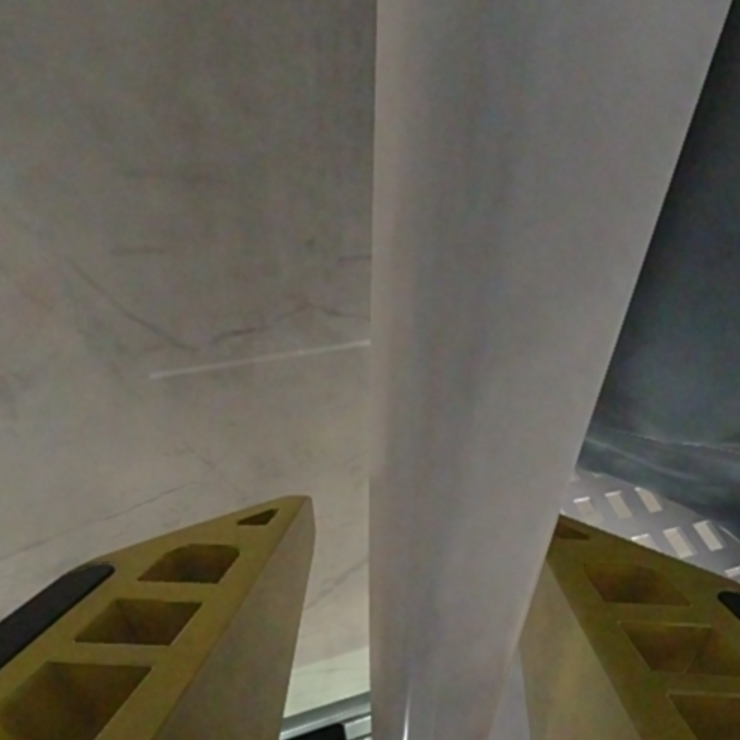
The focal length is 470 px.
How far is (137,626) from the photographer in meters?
0.063

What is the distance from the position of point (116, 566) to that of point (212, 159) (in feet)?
0.283

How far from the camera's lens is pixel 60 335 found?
0.407 ft

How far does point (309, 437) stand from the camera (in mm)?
158

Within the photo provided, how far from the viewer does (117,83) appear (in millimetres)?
100

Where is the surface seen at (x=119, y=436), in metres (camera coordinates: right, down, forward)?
(-0.072, 0.020, 0.142)

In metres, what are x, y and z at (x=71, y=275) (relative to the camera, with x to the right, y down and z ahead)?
(-0.070, -0.022, 0.117)

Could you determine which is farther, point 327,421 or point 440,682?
point 327,421

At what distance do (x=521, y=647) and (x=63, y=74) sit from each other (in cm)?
13.8

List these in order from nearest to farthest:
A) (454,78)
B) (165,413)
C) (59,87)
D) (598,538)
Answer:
(454,78)
(598,538)
(59,87)
(165,413)

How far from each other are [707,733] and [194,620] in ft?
0.188

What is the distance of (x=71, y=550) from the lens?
0.160m

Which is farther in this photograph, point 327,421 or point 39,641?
point 327,421

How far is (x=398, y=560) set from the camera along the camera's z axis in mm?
32

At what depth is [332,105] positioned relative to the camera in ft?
0.360

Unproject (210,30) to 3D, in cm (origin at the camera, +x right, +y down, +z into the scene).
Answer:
(-3.1, -6.8, 9.9)

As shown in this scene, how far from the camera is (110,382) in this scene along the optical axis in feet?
0.437

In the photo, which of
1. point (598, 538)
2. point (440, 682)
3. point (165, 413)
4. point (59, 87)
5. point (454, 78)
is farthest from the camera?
point (165, 413)

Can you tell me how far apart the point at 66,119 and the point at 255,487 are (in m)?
0.112

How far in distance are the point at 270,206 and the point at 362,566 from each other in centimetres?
15.1

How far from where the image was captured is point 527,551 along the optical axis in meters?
0.031

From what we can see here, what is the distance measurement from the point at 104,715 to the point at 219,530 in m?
0.026

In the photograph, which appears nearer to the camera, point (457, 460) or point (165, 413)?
point (457, 460)
